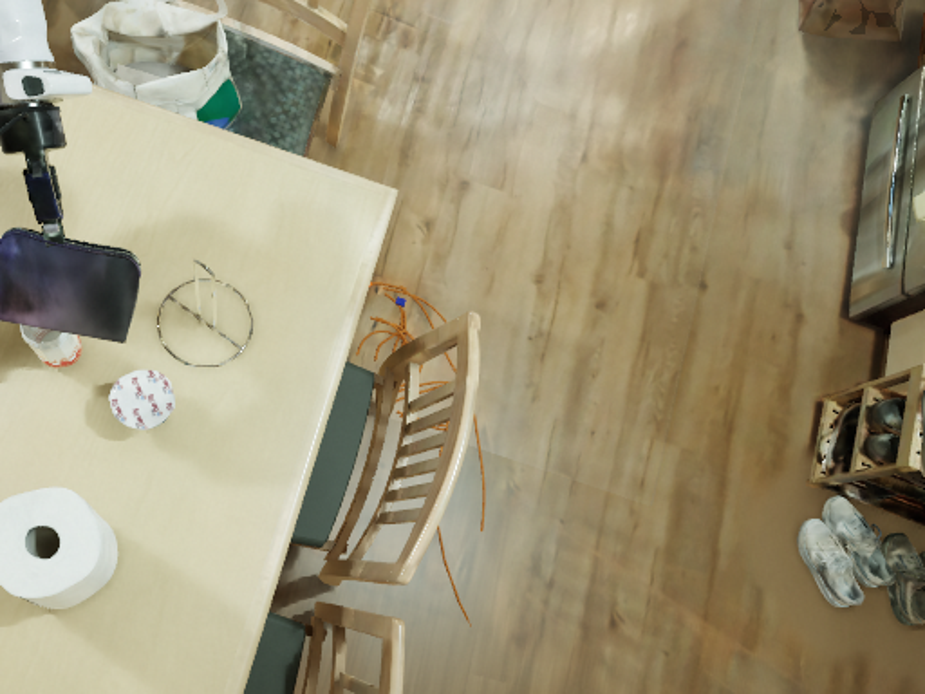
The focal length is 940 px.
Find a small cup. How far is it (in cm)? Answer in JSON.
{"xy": [152, 398], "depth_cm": 145.7}
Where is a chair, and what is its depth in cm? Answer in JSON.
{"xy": [452, 335], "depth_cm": 166.0}
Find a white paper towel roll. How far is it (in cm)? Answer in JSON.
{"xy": [82, 561], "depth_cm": 119.3}
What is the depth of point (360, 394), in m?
1.930
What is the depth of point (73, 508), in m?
1.207
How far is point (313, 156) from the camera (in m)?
2.531
